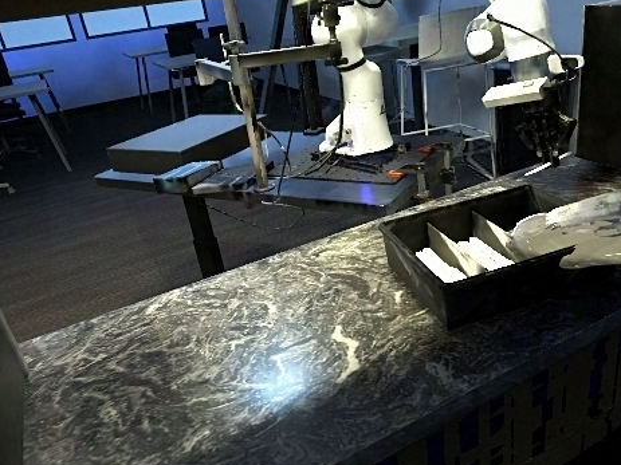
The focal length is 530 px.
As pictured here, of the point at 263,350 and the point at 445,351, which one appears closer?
the point at 445,351

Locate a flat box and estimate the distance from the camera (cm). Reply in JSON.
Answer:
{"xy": [248, 169], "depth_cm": 162.9}

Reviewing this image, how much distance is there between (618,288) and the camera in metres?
0.746

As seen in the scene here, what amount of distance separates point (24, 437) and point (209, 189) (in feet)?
3.180

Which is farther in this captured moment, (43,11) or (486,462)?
(486,462)

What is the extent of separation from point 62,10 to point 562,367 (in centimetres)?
48.2

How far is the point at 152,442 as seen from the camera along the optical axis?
0.632 metres

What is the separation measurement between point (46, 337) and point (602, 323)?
2.627 feet

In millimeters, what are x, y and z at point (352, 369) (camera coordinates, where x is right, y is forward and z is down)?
(54, 688, 176)

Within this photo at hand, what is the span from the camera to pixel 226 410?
0.659 m

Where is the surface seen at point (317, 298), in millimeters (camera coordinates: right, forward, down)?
(12, 856, 105)

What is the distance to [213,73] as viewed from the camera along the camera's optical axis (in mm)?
1084

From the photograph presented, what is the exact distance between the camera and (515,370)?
48.3cm

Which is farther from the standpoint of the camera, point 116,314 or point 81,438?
point 116,314

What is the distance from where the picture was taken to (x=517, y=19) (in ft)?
3.167

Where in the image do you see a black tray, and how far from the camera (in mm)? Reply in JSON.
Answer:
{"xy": [479, 292], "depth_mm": 703}

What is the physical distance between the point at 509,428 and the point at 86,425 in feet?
1.637

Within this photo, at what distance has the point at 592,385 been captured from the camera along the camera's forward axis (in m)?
0.562

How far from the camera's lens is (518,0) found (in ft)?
3.133
